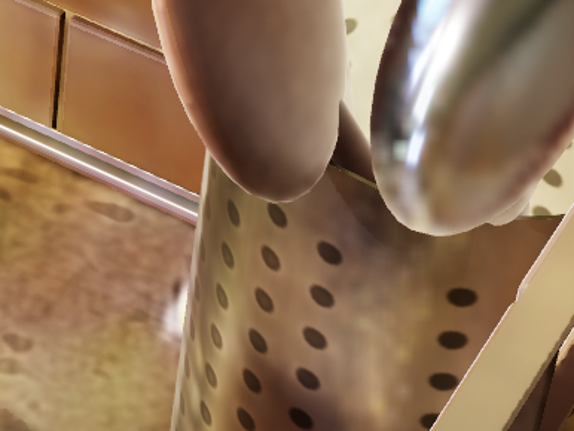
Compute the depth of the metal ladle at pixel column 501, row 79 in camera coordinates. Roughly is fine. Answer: Roughly 55 cm.
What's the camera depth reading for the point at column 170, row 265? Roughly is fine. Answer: About 90 cm.
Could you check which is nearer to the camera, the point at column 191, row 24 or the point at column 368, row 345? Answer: The point at column 191, row 24 is closer to the camera.
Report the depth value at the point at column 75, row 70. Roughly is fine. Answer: 90 cm from the camera.
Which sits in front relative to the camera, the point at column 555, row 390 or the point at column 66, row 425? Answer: The point at column 555, row 390 is closest.
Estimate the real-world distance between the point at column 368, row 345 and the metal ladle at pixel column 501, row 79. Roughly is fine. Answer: I get 16 cm.
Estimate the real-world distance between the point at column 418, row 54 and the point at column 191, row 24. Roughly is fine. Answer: ~7 cm
